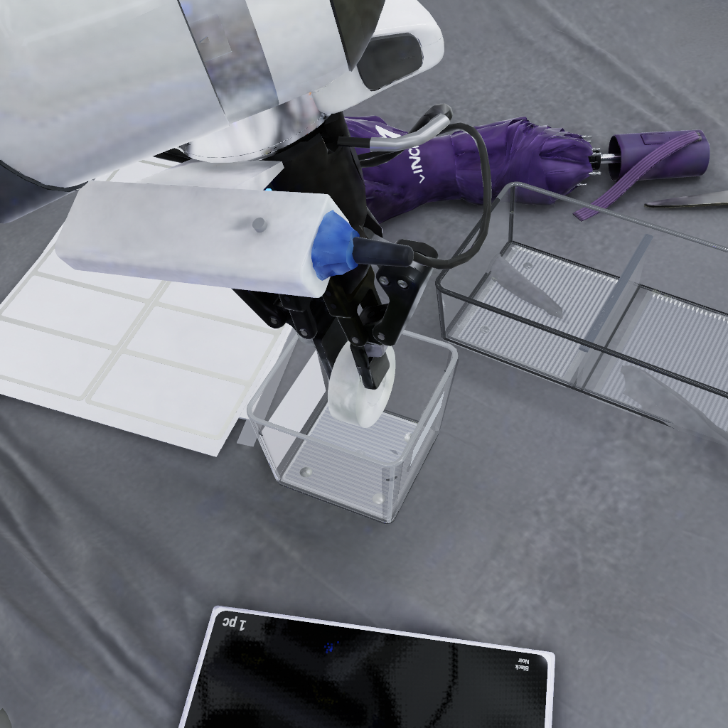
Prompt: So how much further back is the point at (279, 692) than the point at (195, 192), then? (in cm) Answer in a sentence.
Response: The extra depth of the point at (279, 692) over the point at (195, 192) is 11.4 cm.

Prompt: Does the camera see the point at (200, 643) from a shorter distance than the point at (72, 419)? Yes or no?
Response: yes

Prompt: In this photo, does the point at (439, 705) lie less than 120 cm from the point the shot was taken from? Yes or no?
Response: yes

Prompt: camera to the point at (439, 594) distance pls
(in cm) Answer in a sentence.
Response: From where the picture was taken, the point at (439, 594) is about 60.1 cm away.

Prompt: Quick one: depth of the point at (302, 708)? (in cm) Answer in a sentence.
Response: In this image, the depth of the point at (302, 708) is roughly 54.1 cm.

